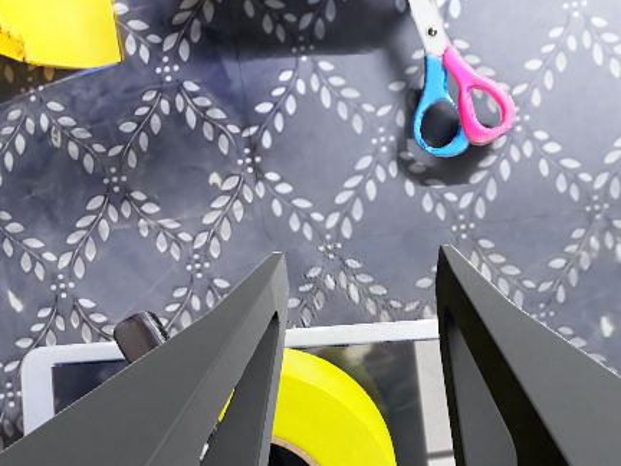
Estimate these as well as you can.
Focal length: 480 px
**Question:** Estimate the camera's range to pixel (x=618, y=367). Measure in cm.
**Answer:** 28.7 cm or so.

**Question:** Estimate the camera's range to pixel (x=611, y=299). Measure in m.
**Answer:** About 0.285 m from the camera.

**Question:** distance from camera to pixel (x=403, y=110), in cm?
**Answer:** 29.5 cm from the camera.

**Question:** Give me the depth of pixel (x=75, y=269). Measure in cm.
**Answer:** 32.2 cm from the camera.

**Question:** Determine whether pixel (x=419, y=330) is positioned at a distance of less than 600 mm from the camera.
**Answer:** Yes

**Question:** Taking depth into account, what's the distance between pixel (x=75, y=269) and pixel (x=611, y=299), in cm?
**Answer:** Estimated: 33.6 cm.

